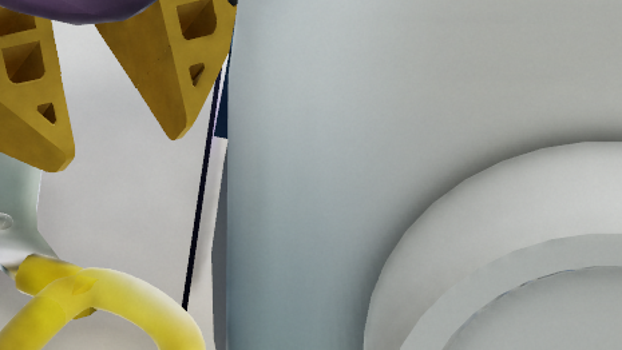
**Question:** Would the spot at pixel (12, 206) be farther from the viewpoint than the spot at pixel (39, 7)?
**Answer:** yes

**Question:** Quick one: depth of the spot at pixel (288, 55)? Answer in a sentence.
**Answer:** The spot at pixel (288, 55) sits 510mm from the camera.

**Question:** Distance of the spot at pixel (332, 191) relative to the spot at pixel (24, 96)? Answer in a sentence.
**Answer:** The segment joining the spot at pixel (24, 96) and the spot at pixel (332, 191) has a length of 319mm.

